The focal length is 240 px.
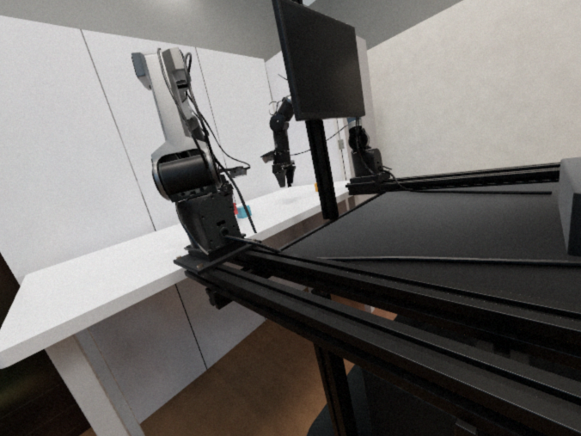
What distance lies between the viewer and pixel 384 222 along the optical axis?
47.7 centimetres

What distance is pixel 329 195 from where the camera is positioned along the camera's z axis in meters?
0.584

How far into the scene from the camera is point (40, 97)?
76.9 cm

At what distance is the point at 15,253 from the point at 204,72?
965 mm

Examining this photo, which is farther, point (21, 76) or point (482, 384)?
point (21, 76)

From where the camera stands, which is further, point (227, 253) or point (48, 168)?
point (48, 168)

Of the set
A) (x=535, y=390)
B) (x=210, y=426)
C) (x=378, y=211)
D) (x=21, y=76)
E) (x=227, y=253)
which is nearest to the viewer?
(x=535, y=390)

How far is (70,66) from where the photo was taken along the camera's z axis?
2.671 ft

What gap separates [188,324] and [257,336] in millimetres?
409

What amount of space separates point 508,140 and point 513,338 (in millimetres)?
1568

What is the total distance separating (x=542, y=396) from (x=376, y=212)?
0.455 metres

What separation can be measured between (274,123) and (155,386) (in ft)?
3.976

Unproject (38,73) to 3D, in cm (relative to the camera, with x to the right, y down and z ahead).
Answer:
(-77.1, -44.2, 76.4)

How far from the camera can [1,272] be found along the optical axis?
0.861m

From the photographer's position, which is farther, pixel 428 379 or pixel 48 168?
pixel 48 168

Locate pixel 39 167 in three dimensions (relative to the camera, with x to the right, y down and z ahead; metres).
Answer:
(-0.784, -0.157, 0.770)

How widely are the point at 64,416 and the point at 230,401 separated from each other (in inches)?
26.24

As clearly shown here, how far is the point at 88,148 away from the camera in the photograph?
2.792ft

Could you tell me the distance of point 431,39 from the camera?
135.3 centimetres

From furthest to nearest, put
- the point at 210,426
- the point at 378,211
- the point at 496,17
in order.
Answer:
the point at 496,17 > the point at 210,426 > the point at 378,211

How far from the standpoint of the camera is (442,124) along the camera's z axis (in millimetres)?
1436

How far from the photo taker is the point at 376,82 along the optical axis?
1.633 m

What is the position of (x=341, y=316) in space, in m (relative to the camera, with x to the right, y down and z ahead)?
(0.046, 0.088, 0.206)
